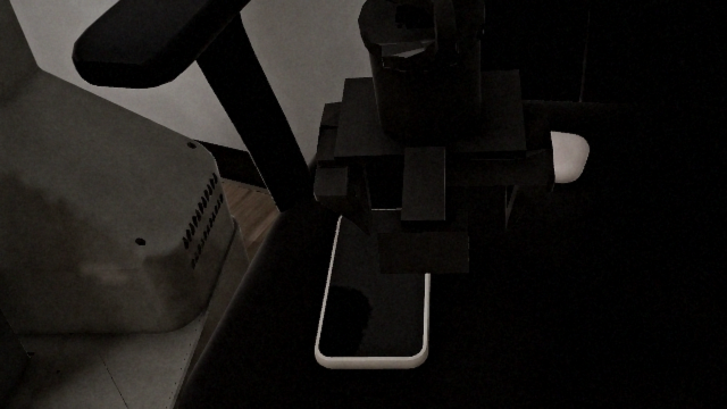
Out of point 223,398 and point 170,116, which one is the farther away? Farther: point 170,116
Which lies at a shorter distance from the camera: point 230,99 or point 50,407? Point 230,99, I think.
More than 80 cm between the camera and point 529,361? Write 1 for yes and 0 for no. 0
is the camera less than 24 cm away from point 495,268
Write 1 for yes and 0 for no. 0
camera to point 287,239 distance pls It's roughly 61.6 cm from the lens.
